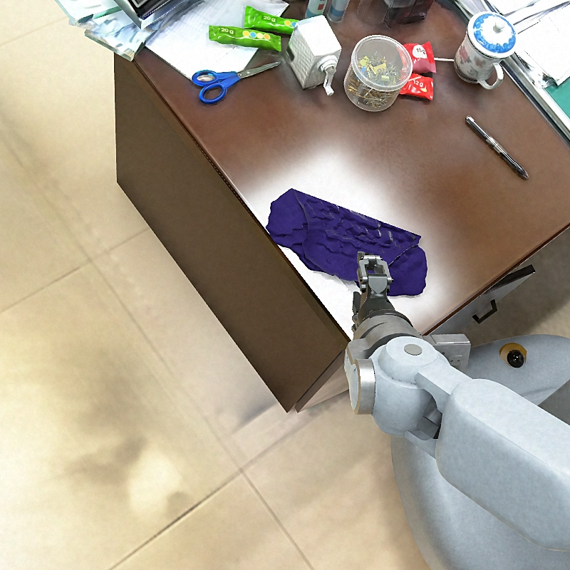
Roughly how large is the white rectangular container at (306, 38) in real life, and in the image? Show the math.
Physical size ~ 11.7 cm
Edge pixels: (305, 90), (319, 15)
Apparent size = sqrt((319 - 305)**2 + (90 - 15)**2) = 76 px
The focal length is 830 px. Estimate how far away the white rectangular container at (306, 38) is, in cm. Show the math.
Depth = focal length * physical size / apparent size = 830 * 11.7 / 76 = 127.8 cm
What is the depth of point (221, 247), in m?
1.643
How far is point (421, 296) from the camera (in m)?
1.264
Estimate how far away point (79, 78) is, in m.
2.074
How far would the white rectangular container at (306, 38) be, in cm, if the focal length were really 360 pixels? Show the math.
Depth = focal length * physical size / apparent size = 360 * 11.7 / 76 = 55.4 cm
